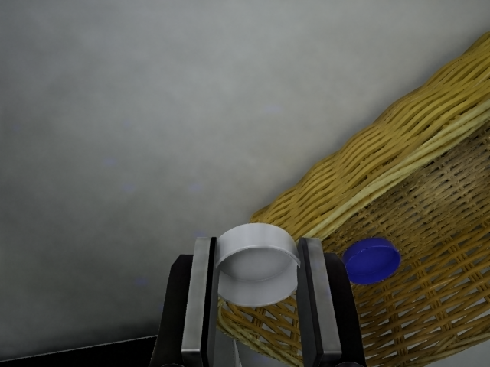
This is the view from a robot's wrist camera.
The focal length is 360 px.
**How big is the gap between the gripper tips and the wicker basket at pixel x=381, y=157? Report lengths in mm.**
74 mm

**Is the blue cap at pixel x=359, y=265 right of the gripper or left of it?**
right

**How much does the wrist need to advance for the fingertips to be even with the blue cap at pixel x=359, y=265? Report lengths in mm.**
76 mm

